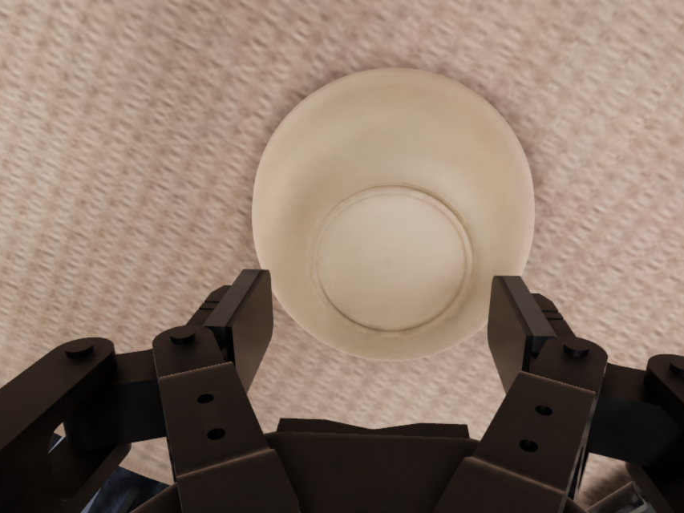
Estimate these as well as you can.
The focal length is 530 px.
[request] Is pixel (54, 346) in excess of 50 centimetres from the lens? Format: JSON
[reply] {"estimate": false}
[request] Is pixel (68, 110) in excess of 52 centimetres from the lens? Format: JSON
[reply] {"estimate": false}
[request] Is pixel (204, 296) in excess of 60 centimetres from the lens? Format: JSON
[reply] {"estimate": false}
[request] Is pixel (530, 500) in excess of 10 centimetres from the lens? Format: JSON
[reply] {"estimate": false}
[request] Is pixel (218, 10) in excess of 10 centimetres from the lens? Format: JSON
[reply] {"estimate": true}
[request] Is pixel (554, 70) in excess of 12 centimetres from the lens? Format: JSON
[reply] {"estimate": true}
